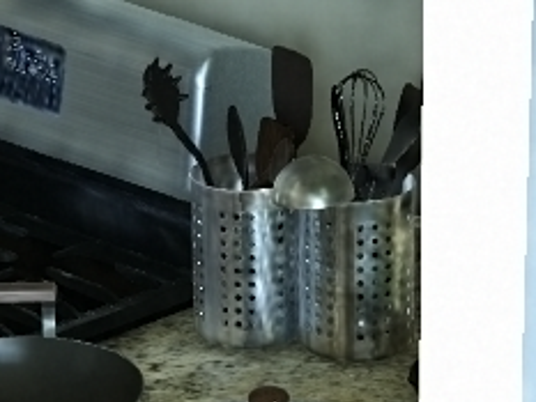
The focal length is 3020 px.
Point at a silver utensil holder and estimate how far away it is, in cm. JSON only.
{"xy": [366, 256], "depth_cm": 309.2}
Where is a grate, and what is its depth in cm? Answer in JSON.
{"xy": [125, 260], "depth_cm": 339.9}
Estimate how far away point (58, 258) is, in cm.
347.9
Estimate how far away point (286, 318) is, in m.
3.18
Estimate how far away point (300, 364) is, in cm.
315.1
